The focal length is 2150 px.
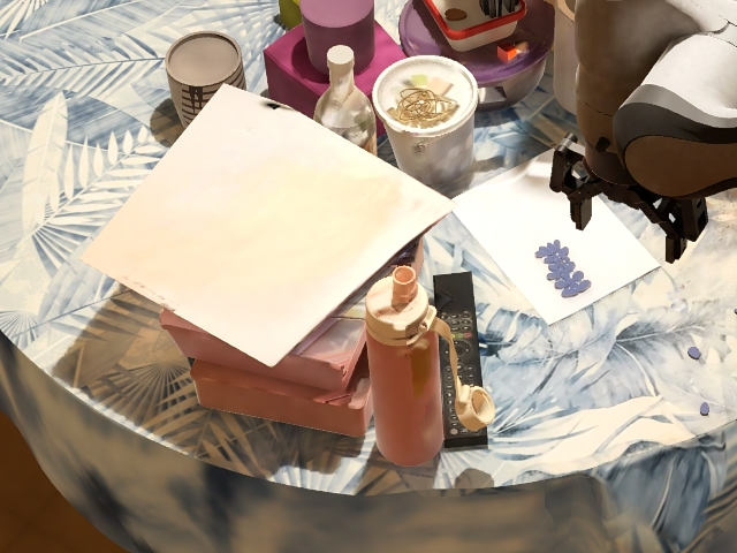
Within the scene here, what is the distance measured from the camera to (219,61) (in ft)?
8.04

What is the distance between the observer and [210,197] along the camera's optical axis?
7.416ft

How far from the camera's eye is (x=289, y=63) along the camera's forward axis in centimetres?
246.0

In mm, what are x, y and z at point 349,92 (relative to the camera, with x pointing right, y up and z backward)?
(-20, 197, -2304)

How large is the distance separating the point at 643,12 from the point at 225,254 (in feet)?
2.09

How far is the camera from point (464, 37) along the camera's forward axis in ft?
7.98

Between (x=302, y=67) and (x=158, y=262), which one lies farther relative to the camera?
(x=302, y=67)

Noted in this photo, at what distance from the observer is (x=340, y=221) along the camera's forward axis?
2.23 meters

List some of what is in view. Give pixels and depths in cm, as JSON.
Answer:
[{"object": "pink water bottle", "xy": [400, 436], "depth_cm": 215.5}, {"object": "white paper sheet", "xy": [610, 256], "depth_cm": 235.5}, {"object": "white cylindrical container", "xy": [441, 139], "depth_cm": 236.4}]

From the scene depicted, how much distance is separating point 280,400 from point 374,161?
0.28 m

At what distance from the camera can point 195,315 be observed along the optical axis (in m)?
2.16

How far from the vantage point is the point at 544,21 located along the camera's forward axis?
2.49 metres

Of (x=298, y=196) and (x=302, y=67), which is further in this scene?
(x=302, y=67)

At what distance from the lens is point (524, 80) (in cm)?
247.1

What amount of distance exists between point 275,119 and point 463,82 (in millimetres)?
221

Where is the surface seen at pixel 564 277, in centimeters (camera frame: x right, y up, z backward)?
(21.3, -0.1, -233.5)

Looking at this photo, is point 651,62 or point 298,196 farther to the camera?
point 298,196

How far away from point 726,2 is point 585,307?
63.1cm
